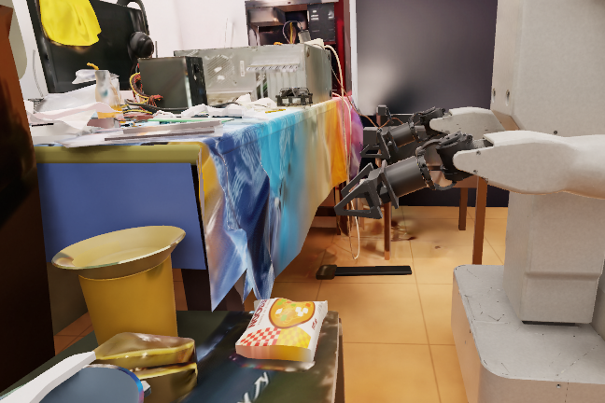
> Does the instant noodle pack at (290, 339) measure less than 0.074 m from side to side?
no
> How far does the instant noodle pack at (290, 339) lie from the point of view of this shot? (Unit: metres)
0.549 m
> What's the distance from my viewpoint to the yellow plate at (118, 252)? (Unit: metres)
0.576 m
